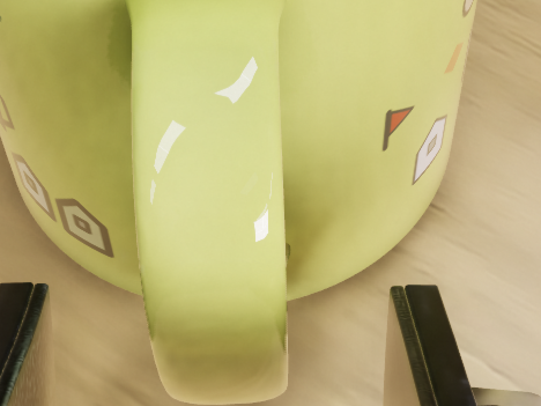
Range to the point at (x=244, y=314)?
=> Around 14.5 cm.
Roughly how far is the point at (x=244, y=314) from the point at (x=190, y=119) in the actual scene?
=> Around 2.4 cm.
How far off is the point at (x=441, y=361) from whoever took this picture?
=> Around 15.9 cm.
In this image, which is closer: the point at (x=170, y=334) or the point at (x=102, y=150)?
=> The point at (x=170, y=334).
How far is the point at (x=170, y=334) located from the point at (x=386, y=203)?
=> Around 6.8 cm.
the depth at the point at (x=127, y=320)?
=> Around 21.7 cm.
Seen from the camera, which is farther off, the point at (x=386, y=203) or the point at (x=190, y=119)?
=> The point at (x=386, y=203).
